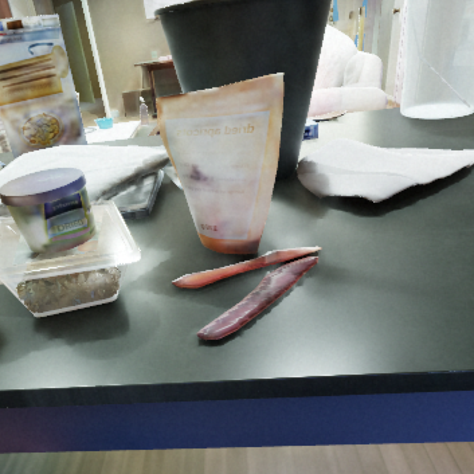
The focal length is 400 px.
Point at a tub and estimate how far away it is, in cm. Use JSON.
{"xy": [44, 219], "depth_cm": 39.6}
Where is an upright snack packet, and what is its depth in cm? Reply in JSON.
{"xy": [219, 160], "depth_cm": 45.4}
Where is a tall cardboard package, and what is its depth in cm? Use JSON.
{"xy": [32, 90], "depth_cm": 92.0}
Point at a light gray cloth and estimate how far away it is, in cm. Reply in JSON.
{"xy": [324, 172], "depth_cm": 65.6}
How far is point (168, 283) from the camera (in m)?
0.456
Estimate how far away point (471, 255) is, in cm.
43.0
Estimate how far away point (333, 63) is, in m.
2.314
